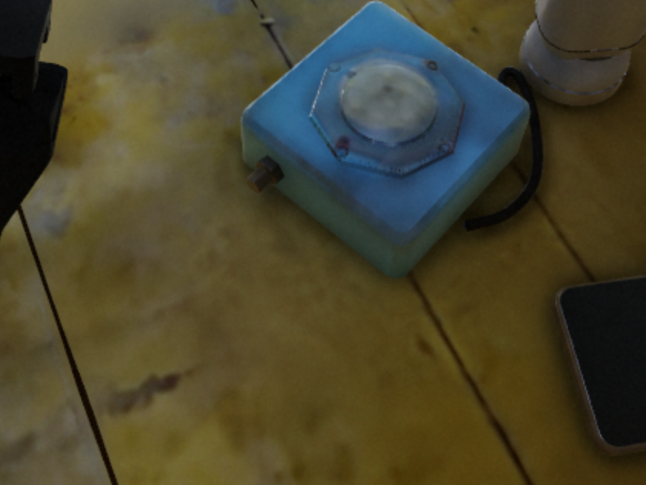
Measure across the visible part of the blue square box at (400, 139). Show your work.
Physical size ≈ 12.7 cm
Opposite edges: (290, 69), (516, 213)
Size in pixels = sqrt((516 - 290)^2 + (213 - 69)^2) = 268 px
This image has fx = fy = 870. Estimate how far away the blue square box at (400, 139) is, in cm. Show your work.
Distance from the camera = focal length * physical size / size in pixels = 870 * 12.7 / 268 = 41.2 cm
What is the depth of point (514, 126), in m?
0.408
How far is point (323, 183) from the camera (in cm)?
38.5
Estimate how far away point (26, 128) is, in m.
0.265
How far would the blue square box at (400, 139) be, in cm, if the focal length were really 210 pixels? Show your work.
Distance from the camera = focal length * physical size / size in pixels = 210 * 12.7 / 268 = 10.0 cm
